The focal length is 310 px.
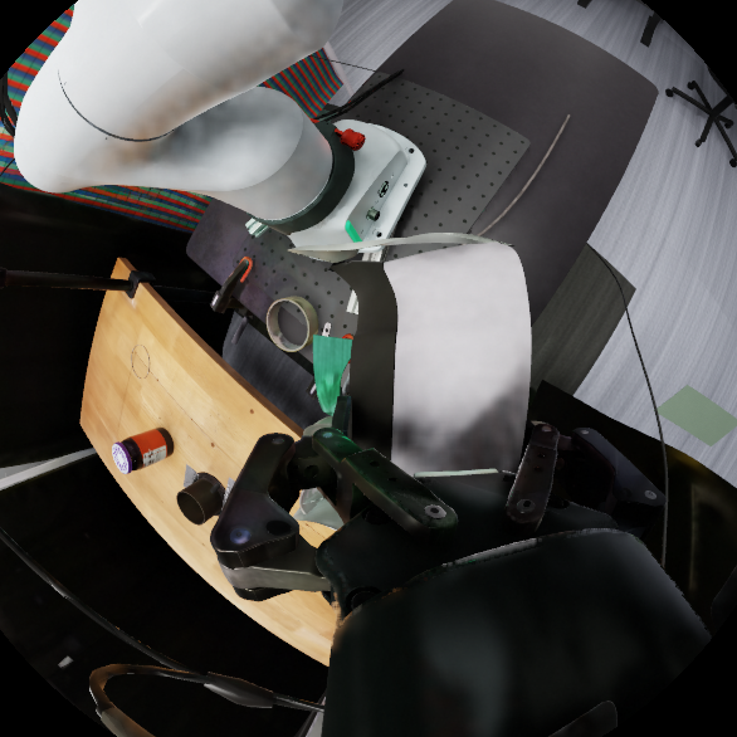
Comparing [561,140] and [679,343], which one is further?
[679,343]

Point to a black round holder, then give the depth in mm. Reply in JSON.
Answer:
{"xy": [205, 498], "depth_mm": 512}

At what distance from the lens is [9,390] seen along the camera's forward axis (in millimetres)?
449

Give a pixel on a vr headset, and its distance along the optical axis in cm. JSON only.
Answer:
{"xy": [421, 406], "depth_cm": 13.2}

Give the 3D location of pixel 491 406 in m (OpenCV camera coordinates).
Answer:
(0.048, 0.015, 0.116)

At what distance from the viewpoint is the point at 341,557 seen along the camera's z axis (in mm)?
65

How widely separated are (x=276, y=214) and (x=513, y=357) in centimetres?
24.8

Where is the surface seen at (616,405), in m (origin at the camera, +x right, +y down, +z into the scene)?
(1.118, 0.180, 1.089)

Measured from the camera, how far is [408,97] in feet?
1.238

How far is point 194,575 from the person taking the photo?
0.780 meters

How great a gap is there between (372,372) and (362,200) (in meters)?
0.252

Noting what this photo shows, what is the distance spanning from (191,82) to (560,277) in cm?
46.7

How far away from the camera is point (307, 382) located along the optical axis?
1.423 meters

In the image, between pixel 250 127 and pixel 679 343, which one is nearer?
pixel 250 127

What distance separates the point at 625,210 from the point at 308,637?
6.440 feet

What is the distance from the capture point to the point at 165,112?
9.1 centimetres

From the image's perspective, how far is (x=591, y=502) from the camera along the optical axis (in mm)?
93

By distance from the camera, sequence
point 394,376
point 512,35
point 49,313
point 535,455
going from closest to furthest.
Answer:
point 535,455 < point 394,376 < point 512,35 < point 49,313

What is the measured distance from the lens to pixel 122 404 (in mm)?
619

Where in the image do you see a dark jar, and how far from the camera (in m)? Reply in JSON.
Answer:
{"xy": [154, 444], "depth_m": 0.519}
